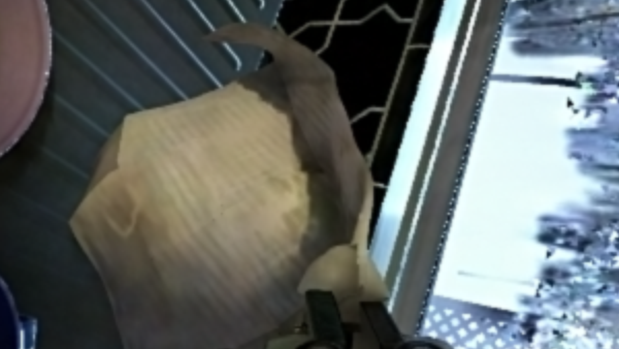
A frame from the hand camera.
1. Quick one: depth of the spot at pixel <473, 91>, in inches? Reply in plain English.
The spot at pixel <473, 91> lies at roughly 25.5 in from the camera.
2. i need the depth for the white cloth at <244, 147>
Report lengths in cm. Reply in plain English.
The camera sees the white cloth at <244, 147> at a depth of 27.6 cm.
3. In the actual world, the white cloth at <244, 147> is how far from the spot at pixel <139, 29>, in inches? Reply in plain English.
The Euclidean distance from the white cloth at <244, 147> to the spot at pixel <139, 29> measures 5.6 in.
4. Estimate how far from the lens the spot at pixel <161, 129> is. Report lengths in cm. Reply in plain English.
Measured from the camera, the spot at pixel <161, 129> is 30.5 cm away.
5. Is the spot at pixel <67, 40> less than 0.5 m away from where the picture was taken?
Yes.
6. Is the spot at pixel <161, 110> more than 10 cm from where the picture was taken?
Yes.
